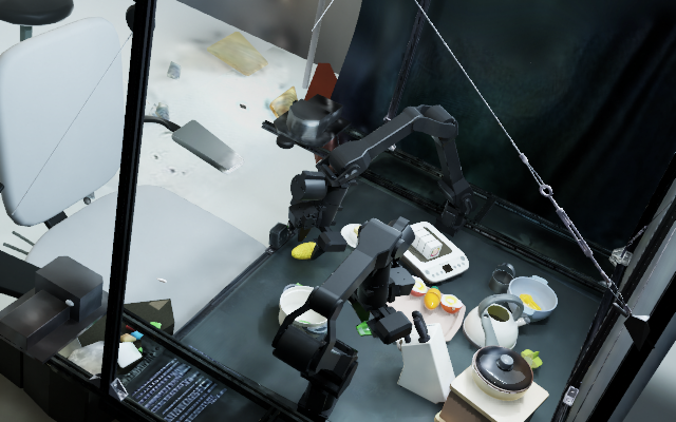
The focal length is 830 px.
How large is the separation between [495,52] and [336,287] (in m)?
1.13

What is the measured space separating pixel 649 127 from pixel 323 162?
2.742ft

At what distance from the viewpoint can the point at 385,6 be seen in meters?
2.37

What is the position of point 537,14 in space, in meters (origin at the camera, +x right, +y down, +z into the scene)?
(0.500, -0.495, 2.092)

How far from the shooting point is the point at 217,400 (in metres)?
1.59

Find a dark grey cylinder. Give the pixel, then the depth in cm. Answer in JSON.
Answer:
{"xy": [496, 287], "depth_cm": 203.0}

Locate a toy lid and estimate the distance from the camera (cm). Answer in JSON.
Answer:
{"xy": [488, 366], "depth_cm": 160.0}

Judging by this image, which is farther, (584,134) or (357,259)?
(584,134)

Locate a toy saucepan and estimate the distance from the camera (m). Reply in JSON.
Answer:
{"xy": [485, 386], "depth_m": 1.583}

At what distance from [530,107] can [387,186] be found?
1.475ft

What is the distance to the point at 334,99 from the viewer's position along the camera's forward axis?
2.53 metres

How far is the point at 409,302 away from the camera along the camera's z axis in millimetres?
1935

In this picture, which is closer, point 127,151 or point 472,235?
point 127,151

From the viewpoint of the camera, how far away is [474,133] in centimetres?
233.7

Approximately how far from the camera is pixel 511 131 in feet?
7.56

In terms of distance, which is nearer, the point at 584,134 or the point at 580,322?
the point at 580,322

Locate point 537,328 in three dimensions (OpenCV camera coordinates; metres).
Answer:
(0.470, 0.278, 1.966)

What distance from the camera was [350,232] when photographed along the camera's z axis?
2.06 m

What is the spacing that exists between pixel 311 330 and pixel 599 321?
2.448ft

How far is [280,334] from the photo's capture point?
4.301ft
